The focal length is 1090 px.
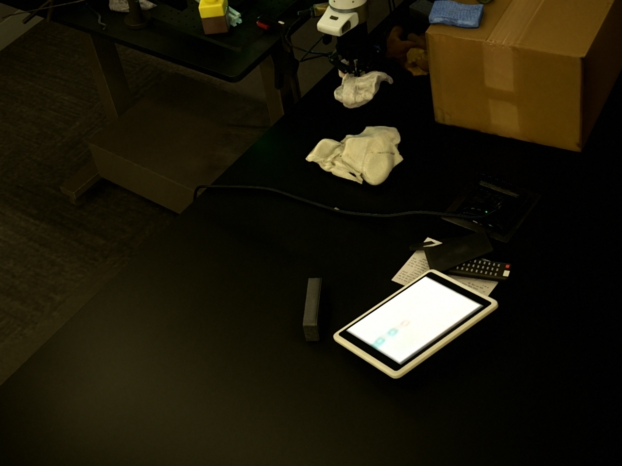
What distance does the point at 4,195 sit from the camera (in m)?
3.789

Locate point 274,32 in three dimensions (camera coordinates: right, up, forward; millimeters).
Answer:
(-88, 490, 2669)

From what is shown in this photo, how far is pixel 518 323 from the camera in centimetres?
212.8

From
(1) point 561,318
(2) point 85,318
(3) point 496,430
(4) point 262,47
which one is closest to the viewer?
(3) point 496,430

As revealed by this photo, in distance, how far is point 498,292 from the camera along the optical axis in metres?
2.192

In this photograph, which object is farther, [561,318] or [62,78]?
[62,78]

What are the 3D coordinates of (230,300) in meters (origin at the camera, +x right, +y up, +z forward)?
(-0.168, -0.141, 2.281)

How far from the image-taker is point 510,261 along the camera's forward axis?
224.6cm

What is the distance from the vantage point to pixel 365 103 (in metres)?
2.609

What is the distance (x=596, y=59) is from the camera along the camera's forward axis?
7.758ft

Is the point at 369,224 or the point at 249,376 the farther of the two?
the point at 369,224

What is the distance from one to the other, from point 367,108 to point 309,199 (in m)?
0.339

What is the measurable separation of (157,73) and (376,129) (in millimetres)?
1813

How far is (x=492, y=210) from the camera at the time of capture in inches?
93.17

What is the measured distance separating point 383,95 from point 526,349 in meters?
0.867

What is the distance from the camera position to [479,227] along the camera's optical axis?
232.6 cm

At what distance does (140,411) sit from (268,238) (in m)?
0.500
